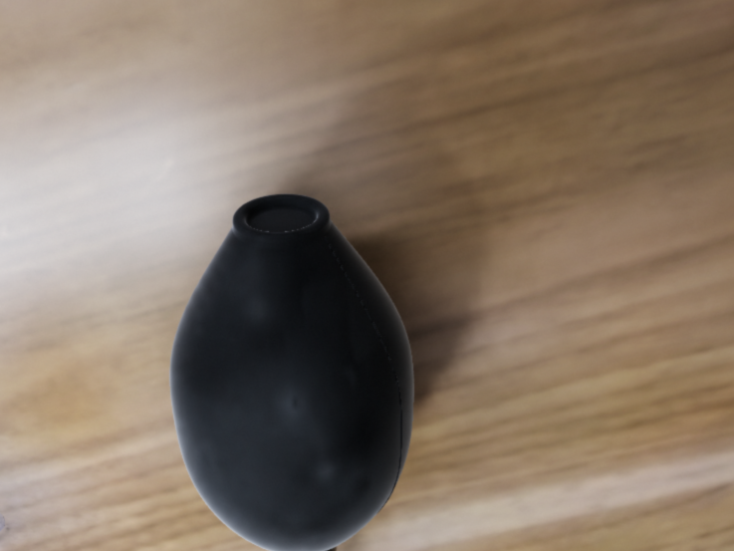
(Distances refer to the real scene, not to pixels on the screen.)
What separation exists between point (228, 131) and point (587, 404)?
116mm

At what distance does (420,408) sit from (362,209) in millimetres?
59

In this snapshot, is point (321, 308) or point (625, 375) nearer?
point (321, 308)

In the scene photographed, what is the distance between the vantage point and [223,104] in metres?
0.17

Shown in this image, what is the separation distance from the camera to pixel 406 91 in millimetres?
174

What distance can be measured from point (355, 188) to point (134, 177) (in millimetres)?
50

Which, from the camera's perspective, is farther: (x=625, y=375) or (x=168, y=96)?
(x=625, y=375)

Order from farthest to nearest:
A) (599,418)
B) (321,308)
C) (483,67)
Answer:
(599,418), (483,67), (321,308)

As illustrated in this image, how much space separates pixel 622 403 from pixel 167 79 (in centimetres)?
14.0

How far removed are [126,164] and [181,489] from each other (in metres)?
0.10

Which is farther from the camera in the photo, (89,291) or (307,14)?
(89,291)

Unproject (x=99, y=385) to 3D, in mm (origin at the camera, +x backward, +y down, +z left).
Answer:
(-208, 29, 70)

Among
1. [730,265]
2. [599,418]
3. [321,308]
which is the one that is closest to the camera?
[321,308]

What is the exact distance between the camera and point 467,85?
173mm

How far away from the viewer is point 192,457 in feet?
0.54

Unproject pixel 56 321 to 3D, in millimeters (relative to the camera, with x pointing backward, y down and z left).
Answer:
(-200, 11, 78)

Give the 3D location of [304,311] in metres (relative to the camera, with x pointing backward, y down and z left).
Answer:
(-0.147, 0.007, 0.012)

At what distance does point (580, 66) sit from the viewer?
172 millimetres

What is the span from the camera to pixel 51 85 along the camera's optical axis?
0.568 feet

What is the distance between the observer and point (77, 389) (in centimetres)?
20.9

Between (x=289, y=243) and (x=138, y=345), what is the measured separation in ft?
0.25

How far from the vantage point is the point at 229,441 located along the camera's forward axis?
152mm

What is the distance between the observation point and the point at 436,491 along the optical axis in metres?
0.23
